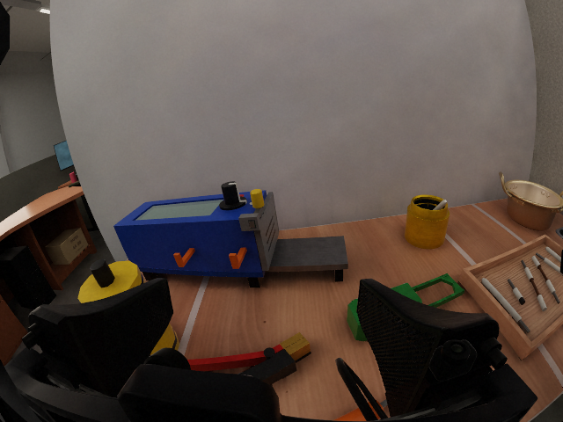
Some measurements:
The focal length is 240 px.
<question>Please find the distance between the blue machine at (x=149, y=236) and the gripper's fingertips.
(1) 28.5 centimetres
(2) 15.0 centimetres</question>
<answer>1</answer>
<question>Please find the distance between the point at (x=222, y=229) and the gripper's fingertips.
(1) 56.5 centimetres
(2) 19.9 centimetres
(3) 95.4 centimetres
(4) 33.5 centimetres</question>
<answer>2</answer>
<question>Please find the distance between the rod @ (x=493, y=290) and the gripper's fingertips.
(1) 32.2 centimetres
(2) 64.8 centimetres
(3) 16.0 centimetres</question>
<answer>1</answer>
<question>Please find the distance between the green caddy @ (x=405, y=292) and the gripper's fingertips.
(1) 4.9 centimetres
(2) 20.7 centimetres
(3) 2.4 centimetres
(4) 10.1 centimetres</question>
<answer>2</answer>
